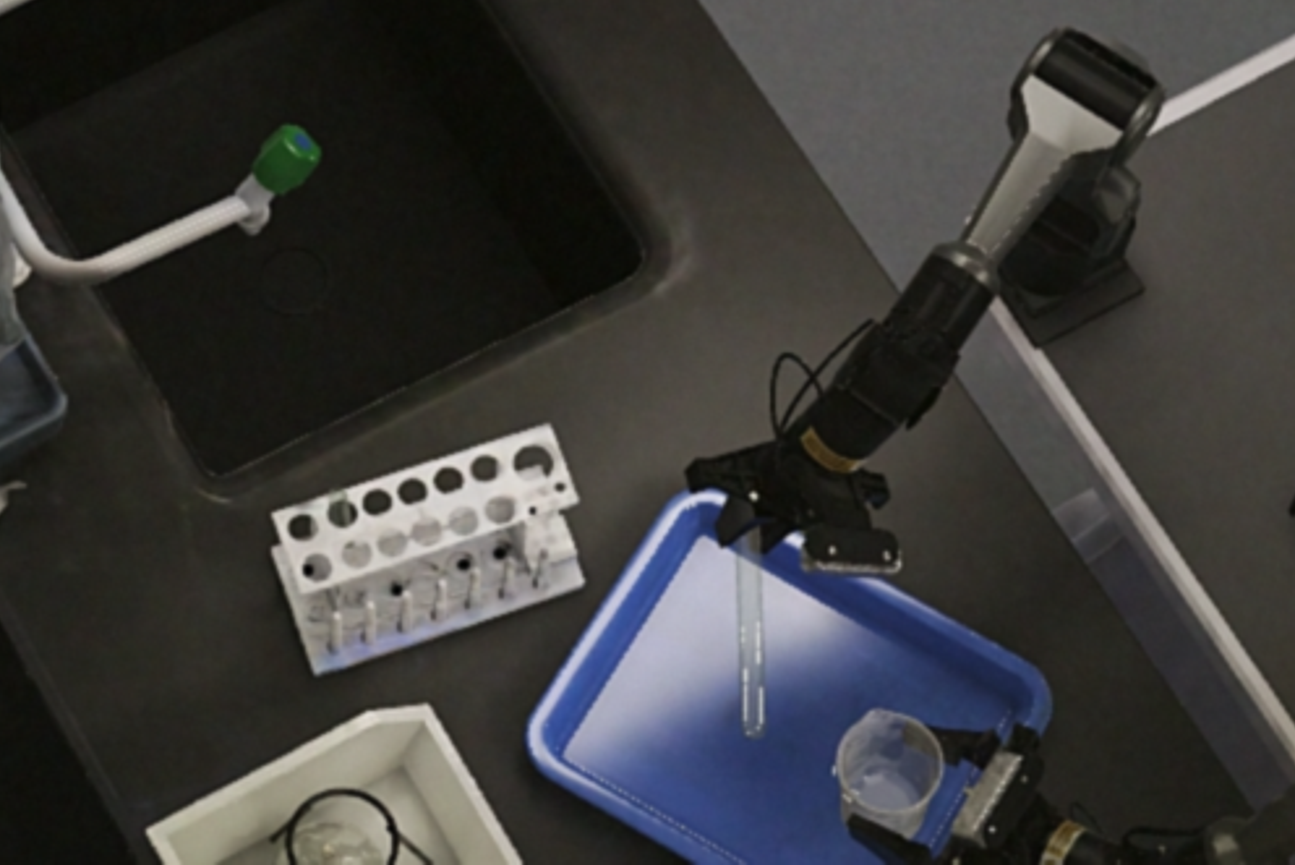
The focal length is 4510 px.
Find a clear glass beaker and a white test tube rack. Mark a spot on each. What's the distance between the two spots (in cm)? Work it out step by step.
Clear glass beaker: at (899, 769), depth ≈ 339.4 cm
White test tube rack: at (358, 620), depth ≈ 350.3 cm
Difference in the image plane ≈ 42.4 cm
Depth difference = 350.3 − 339.4 = 10.9 cm
Straight-line distance = √(difference in the image plane² + depth difference²) = √(42.4² + 10.9²) = 43.8 cm
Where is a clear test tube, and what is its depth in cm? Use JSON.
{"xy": [750, 667], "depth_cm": 331.2}
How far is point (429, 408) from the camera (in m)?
3.590
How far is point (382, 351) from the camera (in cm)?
396.1
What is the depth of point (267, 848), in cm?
342.8
